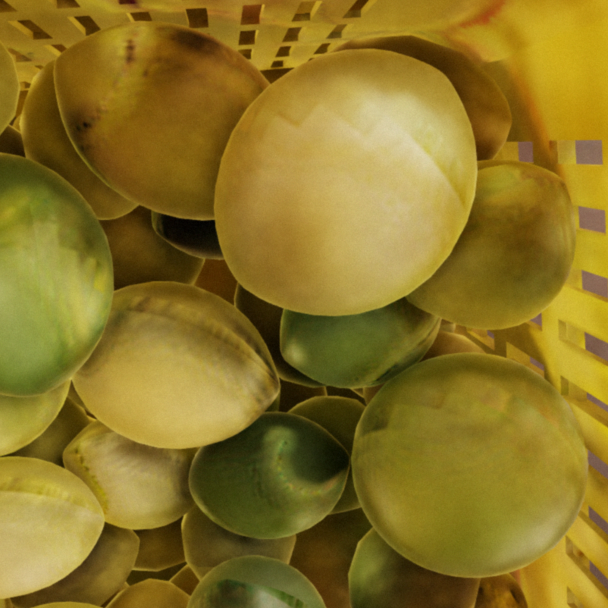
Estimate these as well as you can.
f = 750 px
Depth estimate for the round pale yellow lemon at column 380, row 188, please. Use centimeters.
About 14.1 centimeters.
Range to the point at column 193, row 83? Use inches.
Somewhere near 6.8 inches.
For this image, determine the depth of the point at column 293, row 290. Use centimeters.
About 15.4 centimeters.
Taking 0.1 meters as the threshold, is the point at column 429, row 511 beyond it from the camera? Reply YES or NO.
YES
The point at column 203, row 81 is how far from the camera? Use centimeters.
17.3 centimeters, roughly.
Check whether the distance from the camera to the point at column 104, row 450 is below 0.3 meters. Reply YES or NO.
YES
